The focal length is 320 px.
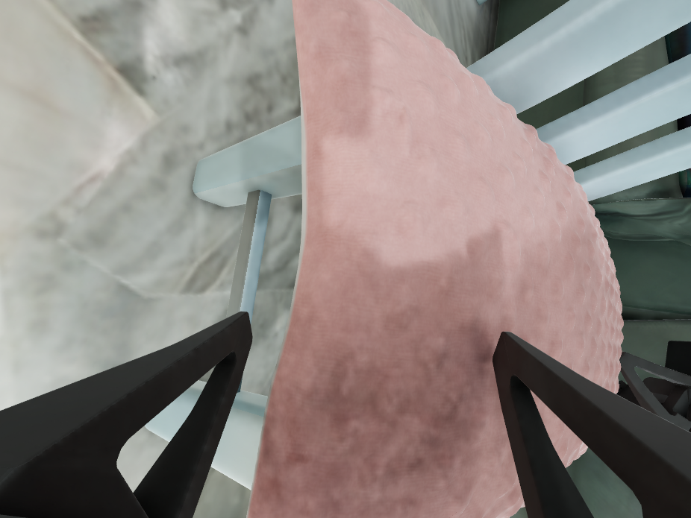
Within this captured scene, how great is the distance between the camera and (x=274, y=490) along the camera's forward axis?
0.308 ft

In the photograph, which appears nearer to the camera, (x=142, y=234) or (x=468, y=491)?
(x=468, y=491)

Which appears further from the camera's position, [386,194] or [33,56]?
[33,56]

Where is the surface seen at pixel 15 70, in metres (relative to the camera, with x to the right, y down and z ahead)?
(-0.302, -0.173, 0.305)

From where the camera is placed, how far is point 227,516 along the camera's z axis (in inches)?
16.08

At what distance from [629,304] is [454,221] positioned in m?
0.804

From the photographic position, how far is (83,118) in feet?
1.106

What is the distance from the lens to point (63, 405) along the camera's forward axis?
57 mm

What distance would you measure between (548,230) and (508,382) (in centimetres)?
9.0

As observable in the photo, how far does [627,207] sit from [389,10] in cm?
80.9

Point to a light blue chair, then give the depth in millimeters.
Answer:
[683,92], 211 millimeters

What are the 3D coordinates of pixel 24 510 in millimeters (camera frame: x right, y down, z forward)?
(-45, 35, 44)

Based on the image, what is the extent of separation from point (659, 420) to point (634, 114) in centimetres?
25.7

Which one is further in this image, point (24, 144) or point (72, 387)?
point (24, 144)

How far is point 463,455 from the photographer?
0.111m

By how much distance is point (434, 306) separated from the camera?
0.105m

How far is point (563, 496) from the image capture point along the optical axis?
0.269ft

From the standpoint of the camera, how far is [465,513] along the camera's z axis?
0.117 m
